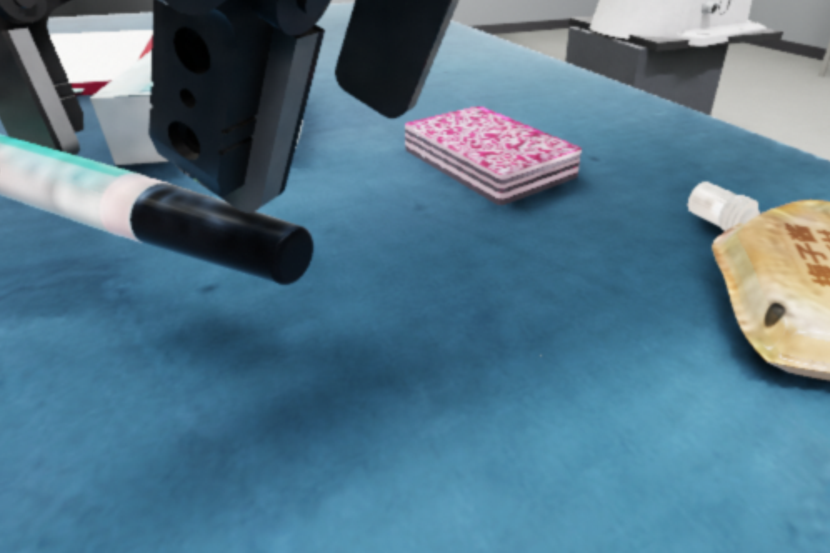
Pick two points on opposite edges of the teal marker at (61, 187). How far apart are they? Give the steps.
Real span ≈ 1.6 cm
Edge pixels: (53, 213), (71, 155)
Span in pixels = √((71 − 53)² + (213 − 155)²) = 61 px
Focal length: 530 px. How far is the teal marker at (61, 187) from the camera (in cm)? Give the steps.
Depth = focal length × real span ÷ span in pixels = 530 × 1.6 ÷ 61 = 13.9 cm
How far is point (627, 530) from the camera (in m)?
0.124
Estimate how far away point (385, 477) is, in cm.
13.5
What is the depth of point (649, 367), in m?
0.170
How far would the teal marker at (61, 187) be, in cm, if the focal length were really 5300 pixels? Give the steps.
Depth = focal length × real span ÷ span in pixels = 5300 × 1.6 ÷ 61 = 139.0 cm
